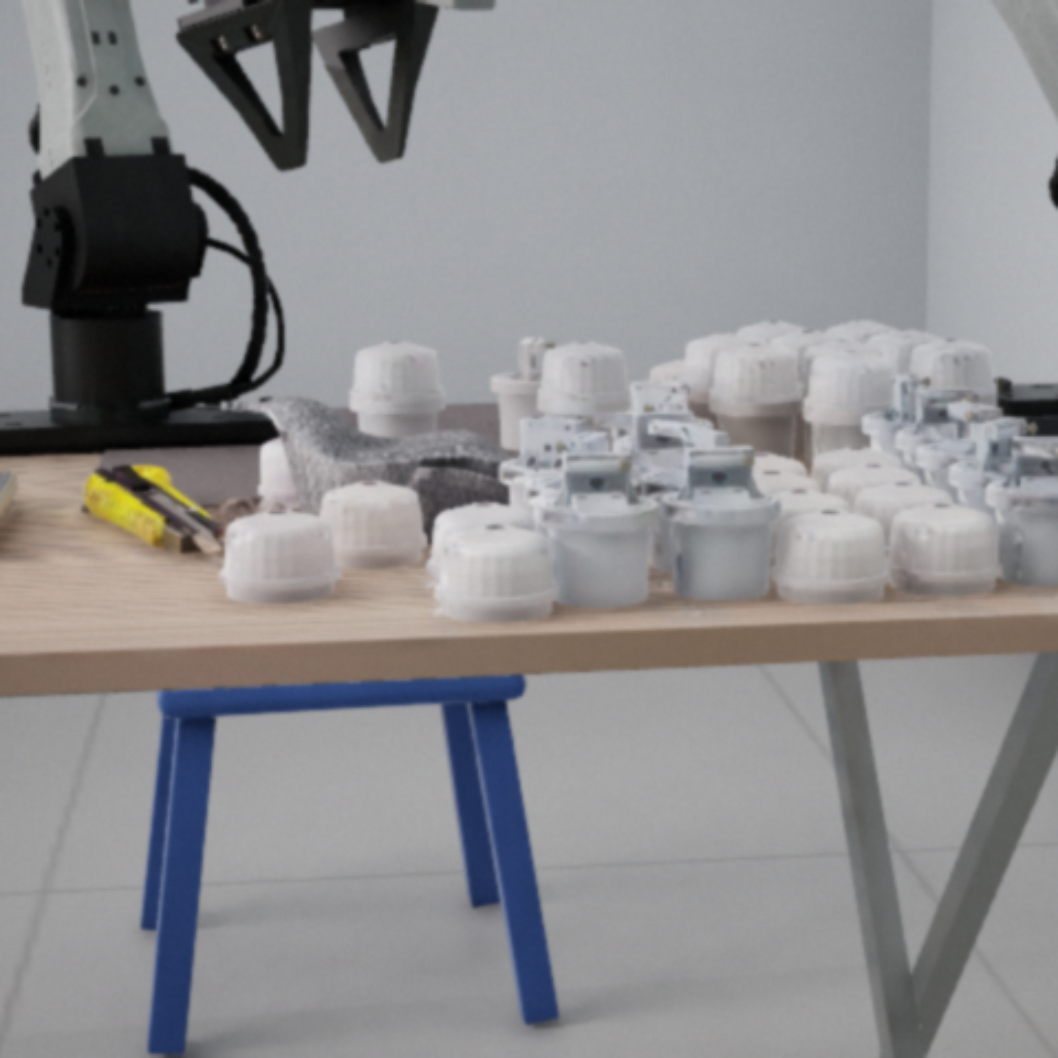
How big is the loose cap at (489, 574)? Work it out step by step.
Physical size ≈ 4.4 cm
Endpoints: (440, 574), (553, 574)
Apparent size = 553 - 440 = 113 px
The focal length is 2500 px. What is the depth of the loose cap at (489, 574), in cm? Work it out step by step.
Depth = focal length · physical size / apparent size = 2500 · 4.4 / 113 = 97.3 cm
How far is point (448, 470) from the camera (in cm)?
111.1
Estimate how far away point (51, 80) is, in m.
1.36
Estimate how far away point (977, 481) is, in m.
1.08
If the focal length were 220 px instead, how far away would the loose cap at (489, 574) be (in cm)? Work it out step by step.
Depth = focal length · physical size / apparent size = 220 · 4.4 / 113 = 8.6 cm
